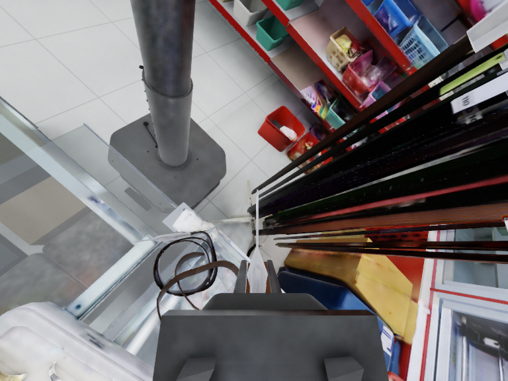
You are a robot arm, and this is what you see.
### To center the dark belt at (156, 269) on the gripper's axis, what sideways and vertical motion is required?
left: 9.4 inches; down: 6.4 inches

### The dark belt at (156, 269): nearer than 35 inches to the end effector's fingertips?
yes

